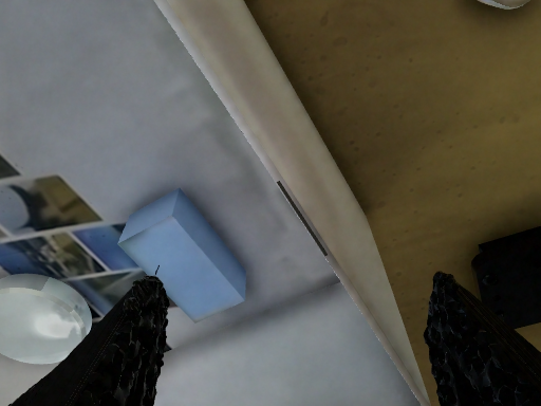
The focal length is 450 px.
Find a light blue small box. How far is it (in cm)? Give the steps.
Location: (182, 259)
Edge pixels: (142, 208), (225, 309)
Apparent size = sqrt((225 - 142)**2 + (309 - 208)**2) = 131 px
Actual size ~ 7.0 cm
Distance from the camera = focal length * actual size / apparent size = 450 * 7.0 / 131 = 24.0 cm
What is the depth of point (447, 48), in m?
0.25
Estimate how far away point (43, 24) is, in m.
0.19
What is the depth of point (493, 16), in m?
0.24
